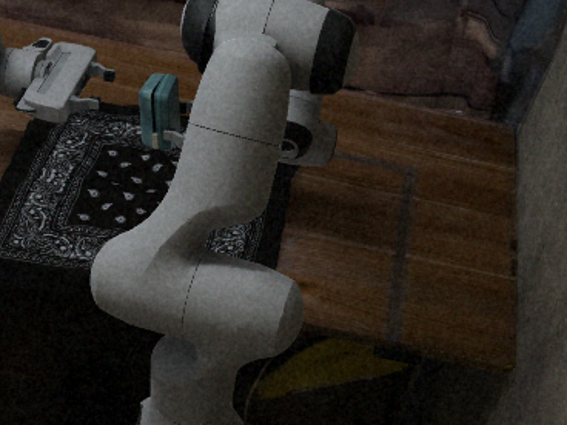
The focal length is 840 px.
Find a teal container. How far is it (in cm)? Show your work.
Pixel: (162, 87)
Edges: (157, 74), (161, 149)
Size in the image = sqrt((161 - 157)^2 + (149 - 74)^2) = 75 px
True size ≈ 13.1 cm
Depth = focal length * true size / size in the image = 840 * 13.1 / 75 = 146.7 cm
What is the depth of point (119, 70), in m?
1.901
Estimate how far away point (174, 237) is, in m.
0.943
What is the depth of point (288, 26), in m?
0.981
